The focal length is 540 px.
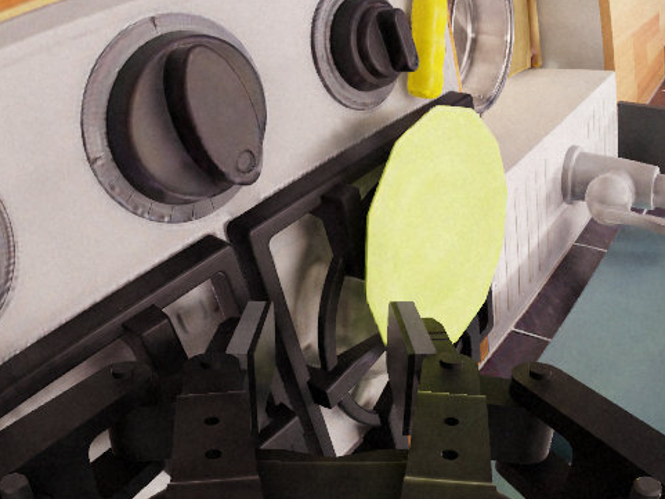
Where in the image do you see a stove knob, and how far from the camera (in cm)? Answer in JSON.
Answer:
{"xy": [166, 129], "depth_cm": 12.8}

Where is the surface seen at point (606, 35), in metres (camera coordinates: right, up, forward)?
(0.278, 0.216, 0.472)

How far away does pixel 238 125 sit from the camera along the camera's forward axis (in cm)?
13.2

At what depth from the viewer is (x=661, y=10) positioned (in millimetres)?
667

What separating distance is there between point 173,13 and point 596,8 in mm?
487

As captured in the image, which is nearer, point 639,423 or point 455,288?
point 639,423

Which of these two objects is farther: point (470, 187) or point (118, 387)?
point (470, 187)

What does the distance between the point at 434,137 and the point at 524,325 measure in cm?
22.8

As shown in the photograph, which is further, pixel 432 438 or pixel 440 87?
pixel 440 87

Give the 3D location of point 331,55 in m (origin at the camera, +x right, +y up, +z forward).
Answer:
(0.000, 0.066, 0.177)

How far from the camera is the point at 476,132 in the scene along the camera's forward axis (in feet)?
0.674

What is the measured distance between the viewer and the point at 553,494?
95 millimetres

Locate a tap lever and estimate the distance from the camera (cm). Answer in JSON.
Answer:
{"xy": [609, 208], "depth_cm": 35.1}

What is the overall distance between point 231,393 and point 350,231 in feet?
0.308

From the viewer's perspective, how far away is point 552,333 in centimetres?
35.5

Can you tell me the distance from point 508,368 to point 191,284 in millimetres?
255

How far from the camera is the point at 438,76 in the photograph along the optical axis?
208 millimetres

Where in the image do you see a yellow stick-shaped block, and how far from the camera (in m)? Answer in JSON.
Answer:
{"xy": [427, 40], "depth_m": 0.202}

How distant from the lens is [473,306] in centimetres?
23.0

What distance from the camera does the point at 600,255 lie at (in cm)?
42.0

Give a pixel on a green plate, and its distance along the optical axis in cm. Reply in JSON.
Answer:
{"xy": [458, 206], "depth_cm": 21.5}
